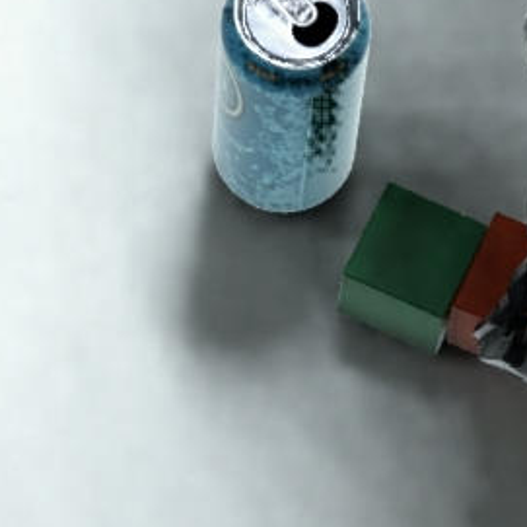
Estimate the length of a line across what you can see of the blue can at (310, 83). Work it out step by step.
Physical size: about 6.5 cm
Edges: (216, 76), (363, 87)
Apparent size = sqrt((363 - 216)^2 + (87 - 76)^2) = 147 px
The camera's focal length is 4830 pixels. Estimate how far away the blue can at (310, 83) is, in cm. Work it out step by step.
Distance from the camera = focal length * physical size / apparent size = 4830 * 6.5 / 147 = 213.6 cm
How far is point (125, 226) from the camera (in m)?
2.20
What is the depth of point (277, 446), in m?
2.16
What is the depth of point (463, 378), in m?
2.17
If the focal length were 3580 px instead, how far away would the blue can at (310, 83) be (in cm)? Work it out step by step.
Distance from the camera = focal length * physical size / apparent size = 3580 * 6.5 / 147 = 158.3 cm
